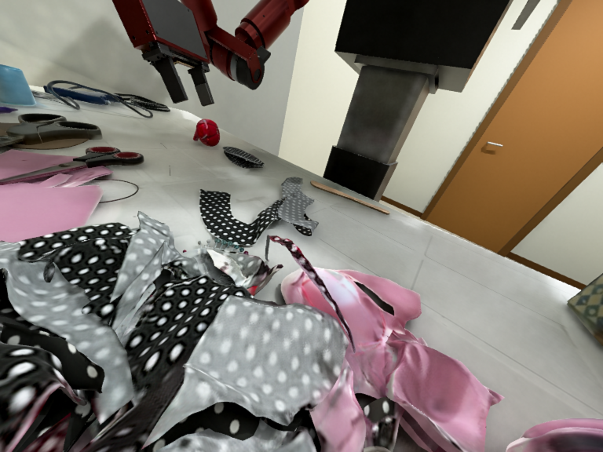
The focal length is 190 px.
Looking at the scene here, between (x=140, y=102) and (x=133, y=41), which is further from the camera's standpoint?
(x=140, y=102)

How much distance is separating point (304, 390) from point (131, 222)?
19.0 cm

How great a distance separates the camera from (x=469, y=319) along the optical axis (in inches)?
6.30

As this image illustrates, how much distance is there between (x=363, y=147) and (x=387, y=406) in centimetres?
50.5

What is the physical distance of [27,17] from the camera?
45.0 cm

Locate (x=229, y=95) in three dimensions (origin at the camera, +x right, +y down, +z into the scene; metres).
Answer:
(-0.327, -0.595, 0.869)

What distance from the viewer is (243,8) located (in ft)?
2.458

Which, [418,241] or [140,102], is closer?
[418,241]

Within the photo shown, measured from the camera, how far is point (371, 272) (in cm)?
18.5

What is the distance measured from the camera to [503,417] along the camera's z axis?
10.4 centimetres

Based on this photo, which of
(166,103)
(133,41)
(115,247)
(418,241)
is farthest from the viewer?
(166,103)

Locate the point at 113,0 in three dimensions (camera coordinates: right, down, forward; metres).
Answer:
(-0.274, -0.329, 0.278)

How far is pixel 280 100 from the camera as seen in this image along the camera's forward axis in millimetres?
1088

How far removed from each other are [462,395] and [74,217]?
279mm

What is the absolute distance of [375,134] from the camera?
464 mm

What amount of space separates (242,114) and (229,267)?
1038 mm

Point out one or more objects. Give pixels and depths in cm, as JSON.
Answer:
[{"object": "grey polka dot scrap", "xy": [279, 373], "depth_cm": 8.2}, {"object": "polka dot fabric strip", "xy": [293, 216], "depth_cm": 22.5}, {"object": "black polka dot strip", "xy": [212, 212], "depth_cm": 20.8}, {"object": "polka dot fabric scrap", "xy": [75, 327], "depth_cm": 7.8}, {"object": "large grey scissors", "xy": [29, 125], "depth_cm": 25.1}]

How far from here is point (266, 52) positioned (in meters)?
0.530
